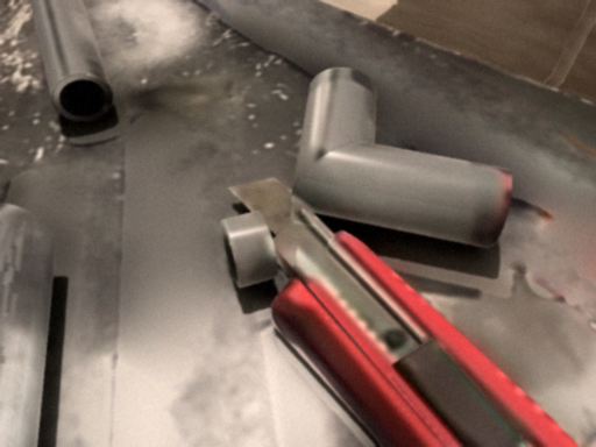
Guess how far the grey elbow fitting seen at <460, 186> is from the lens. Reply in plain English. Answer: It's about 6.1 inches away.
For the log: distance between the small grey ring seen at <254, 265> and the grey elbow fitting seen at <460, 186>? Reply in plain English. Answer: Roughly 2.6 inches in a straight line.
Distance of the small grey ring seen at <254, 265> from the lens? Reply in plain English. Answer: I'd say 5.8 inches.
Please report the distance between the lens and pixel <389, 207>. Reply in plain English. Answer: Depth: 6.3 inches.
